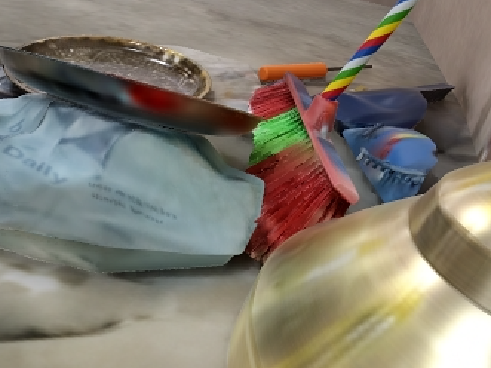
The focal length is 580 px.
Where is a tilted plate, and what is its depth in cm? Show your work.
Location: (141, 106)
Edge pixels: (3, 63), (250, 131)
Apparent size = √((250 − 3)² + (131 − 63)²) = 256 px
Actual size ≈ 22.3 cm
Depth = focal length × actual size ÷ apparent size = 580 × 22.3 ÷ 256 = 50.5 cm
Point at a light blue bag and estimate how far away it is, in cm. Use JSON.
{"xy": [107, 195], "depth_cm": 45.3}
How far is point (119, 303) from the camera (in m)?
0.444
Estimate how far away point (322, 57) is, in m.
1.197
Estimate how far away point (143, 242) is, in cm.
45.3
